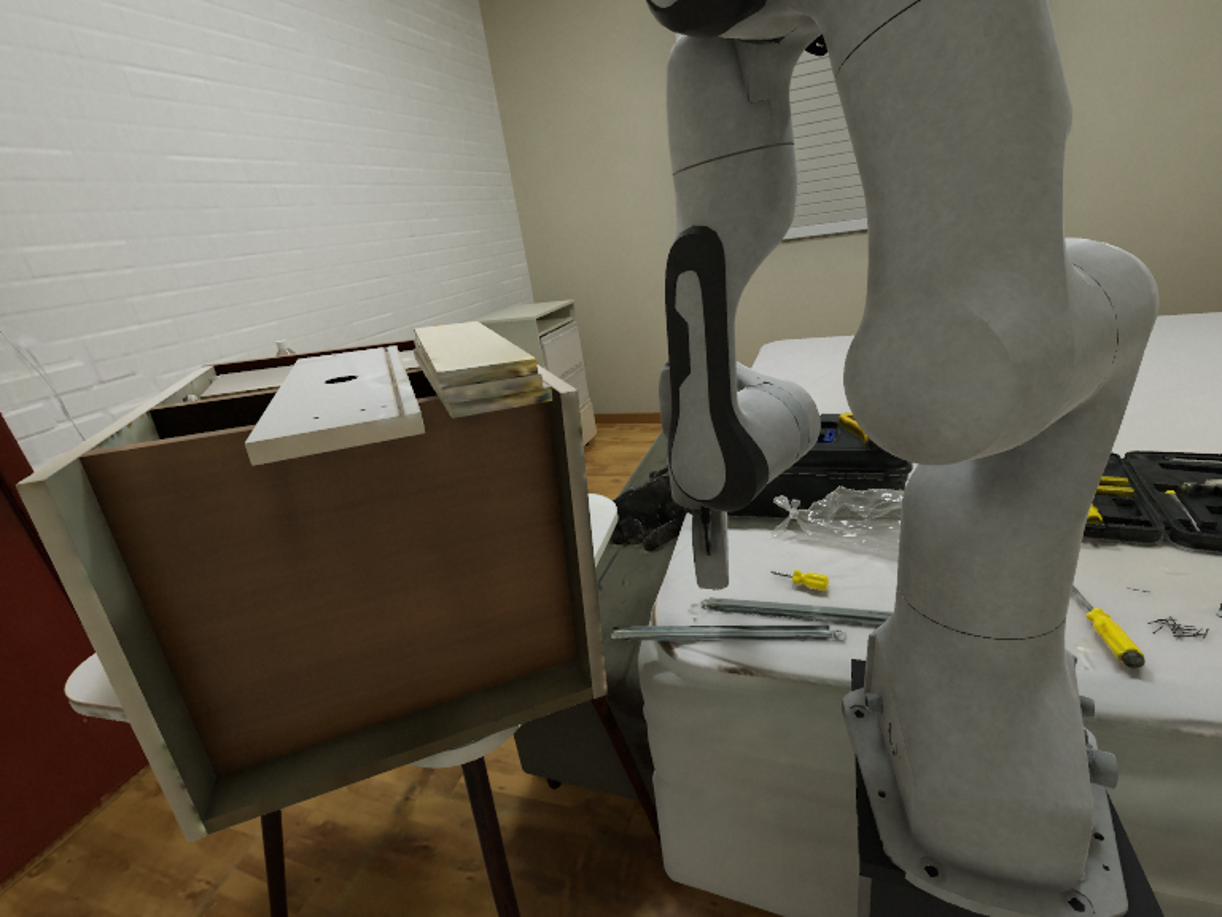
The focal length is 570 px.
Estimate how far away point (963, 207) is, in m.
0.305
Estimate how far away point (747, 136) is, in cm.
46.9
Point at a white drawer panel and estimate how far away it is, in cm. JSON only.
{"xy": [468, 408], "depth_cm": 43.7}
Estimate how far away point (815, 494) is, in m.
1.014
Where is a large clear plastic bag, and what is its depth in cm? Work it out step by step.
Location: (825, 522)
Edges: (834, 542), (839, 487)
Apparent span = √((839 - 834)² + (542 - 487)²) = 55 px
Actual span ≈ 9.2 cm
Distance from the camera = focal length · actual span / apparent span = 570 · 9.2 / 55 = 95.3 cm
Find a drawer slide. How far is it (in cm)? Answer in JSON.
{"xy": [842, 613], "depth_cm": 77.7}
